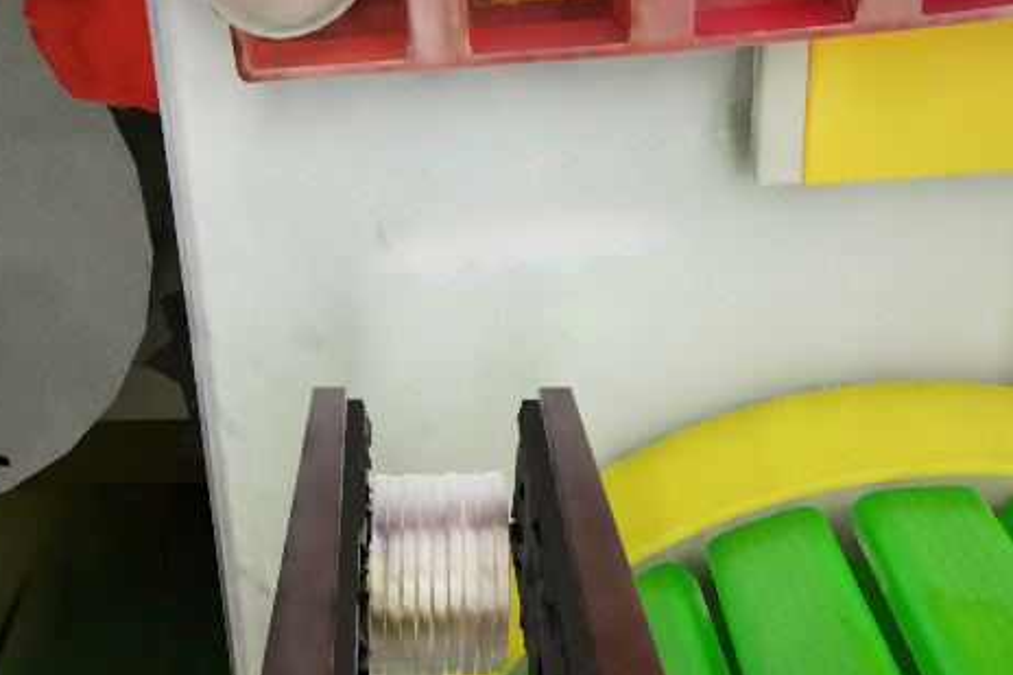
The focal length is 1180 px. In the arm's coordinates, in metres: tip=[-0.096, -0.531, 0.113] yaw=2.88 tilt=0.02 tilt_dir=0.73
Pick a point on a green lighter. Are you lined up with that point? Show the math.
Green lighter: pixel (776, 566)
Where the gripper would land: (431, 269)
Gap right in the image: about 0.050 m
Gap up in the image: about -0.031 m
Image right, in the arm's axes = (cos(yaw), sin(yaw)) = (cos(2.88), sin(2.88)) = (-0.966, 0.259)
Image up, in the arm's axes = (-sin(yaw), cos(yaw)) = (-0.259, -0.966)
Move = gap right * image right + gap up * image up = 0.050 * (-0.966, 0.259) + (-0.031) * (-0.259, -0.966) = (-0.040, 0.043) m
Goal = tip + move = (-0.096, -0.531) + (-0.040, 0.043) = (-0.136, -0.488) m
Length of the move = sqrt((-0.040)^2 + 0.043^2) = 0.059 m
Lined up (within 0.02 m)? 0.059 >= 0.02, so no
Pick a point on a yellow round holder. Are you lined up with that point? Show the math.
Yellow round holder: pixel (1011, 435)
Where the gripper would land: (431, 269)
Gap right in the image: about 0.089 m
Gap up in the image: about -0.020 m
Image right, in the arm's axes = (cos(yaw), sin(yaw)) = (cos(2.88), sin(2.88)) = (-0.966, 0.259)
Image up, in the arm's axes = (-sin(yaw), cos(yaw)) = (-0.259, -0.966)
Move = gap right * image right + gap up * image up = 0.089 * (-0.966, 0.259) + (-0.020) * (-0.259, -0.966) = (-0.081, 0.042) m
Goal = tip + move = (-0.096, -0.531) + (-0.081, 0.042) = (-0.177, -0.489) m
Length of the move = sqrt((-0.081)^2 + 0.042^2) = 0.091 m
Lined up (within 0.02 m)? 0.091 >= 0.02, so no
